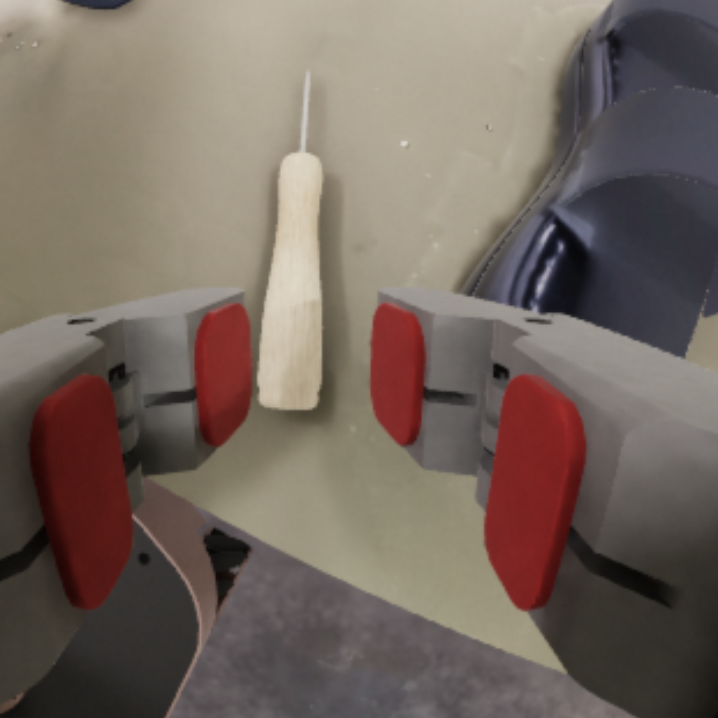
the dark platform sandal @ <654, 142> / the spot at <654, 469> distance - 12 centimetres
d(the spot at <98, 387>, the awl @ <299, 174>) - 15 centimetres
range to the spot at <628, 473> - 5 centimetres
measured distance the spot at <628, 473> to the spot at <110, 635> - 53 centimetres
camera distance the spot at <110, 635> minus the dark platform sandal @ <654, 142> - 29 centimetres
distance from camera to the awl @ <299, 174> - 19 centimetres
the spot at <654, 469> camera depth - 5 centimetres
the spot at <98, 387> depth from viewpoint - 6 centimetres
